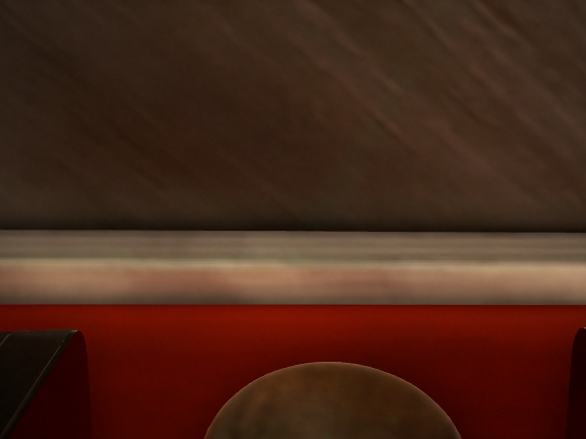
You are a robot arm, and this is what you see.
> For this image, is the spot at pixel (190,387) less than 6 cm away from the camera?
No
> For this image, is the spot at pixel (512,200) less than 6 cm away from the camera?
No
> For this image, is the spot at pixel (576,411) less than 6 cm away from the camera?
No
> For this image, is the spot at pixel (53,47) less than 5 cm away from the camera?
No
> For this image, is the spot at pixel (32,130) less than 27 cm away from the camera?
Yes
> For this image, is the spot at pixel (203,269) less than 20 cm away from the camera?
Yes
